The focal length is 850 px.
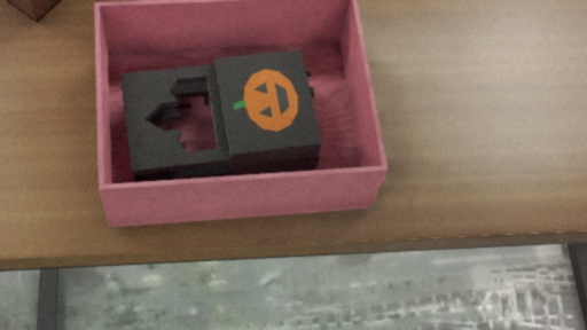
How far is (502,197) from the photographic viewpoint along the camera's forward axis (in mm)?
526

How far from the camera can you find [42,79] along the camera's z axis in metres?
0.53

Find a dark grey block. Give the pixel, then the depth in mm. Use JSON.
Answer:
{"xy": [244, 101], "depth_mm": 489}

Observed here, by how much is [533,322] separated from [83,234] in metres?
1.11

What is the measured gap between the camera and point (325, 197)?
49.0 cm

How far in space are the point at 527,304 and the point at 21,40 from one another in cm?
112.8

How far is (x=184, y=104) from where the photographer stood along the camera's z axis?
1.723 feet

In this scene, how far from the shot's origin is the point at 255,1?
1.661ft

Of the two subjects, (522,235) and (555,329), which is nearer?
(522,235)

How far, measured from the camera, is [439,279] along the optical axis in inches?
57.46

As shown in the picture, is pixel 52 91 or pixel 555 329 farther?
pixel 555 329

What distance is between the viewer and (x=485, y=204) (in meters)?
0.52

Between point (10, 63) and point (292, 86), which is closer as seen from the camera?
point (292, 86)

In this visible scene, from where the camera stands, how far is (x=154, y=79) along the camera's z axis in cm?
49.6

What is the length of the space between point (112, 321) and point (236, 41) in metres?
0.93

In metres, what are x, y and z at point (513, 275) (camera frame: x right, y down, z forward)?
(0.383, 0.193, 1.475)

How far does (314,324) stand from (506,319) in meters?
0.33

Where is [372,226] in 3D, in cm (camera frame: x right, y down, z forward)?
(4.7, 3.7, 50.9)
